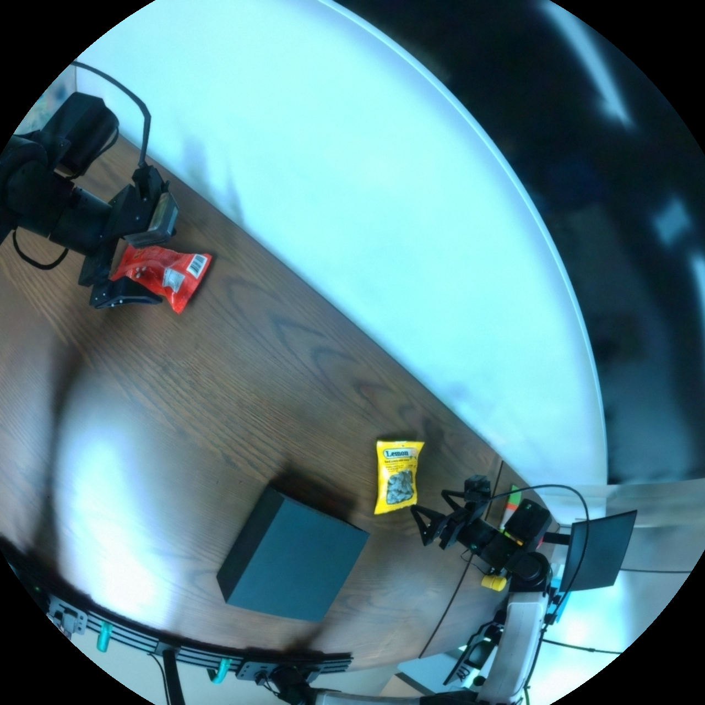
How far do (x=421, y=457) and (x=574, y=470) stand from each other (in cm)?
86.1

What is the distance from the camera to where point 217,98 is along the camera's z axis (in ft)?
0.929

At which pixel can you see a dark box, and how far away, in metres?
(279, 543), 0.325 metres

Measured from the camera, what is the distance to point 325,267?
563 millimetres

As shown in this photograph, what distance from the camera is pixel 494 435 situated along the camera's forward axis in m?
0.896

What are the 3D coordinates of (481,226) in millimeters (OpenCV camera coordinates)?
(183, -180, 340)

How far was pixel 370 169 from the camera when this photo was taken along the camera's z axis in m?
0.338

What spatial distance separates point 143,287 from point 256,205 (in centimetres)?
34.1

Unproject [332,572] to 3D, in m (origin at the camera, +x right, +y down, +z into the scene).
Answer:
(-0.032, 0.364, 0.360)

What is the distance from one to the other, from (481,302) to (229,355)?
438mm

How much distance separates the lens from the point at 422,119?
0.247m

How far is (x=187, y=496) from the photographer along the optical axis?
0.334 metres

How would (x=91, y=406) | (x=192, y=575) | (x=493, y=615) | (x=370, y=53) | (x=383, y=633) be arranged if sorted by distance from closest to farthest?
(x=370, y=53), (x=91, y=406), (x=192, y=575), (x=383, y=633), (x=493, y=615)

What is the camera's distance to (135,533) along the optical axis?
0.267m

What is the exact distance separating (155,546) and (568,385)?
868 millimetres

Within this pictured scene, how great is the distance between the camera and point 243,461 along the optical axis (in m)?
0.399

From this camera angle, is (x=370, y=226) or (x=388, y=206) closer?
(x=388, y=206)

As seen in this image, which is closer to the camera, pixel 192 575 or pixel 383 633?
pixel 192 575

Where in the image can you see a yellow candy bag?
(398, 495)
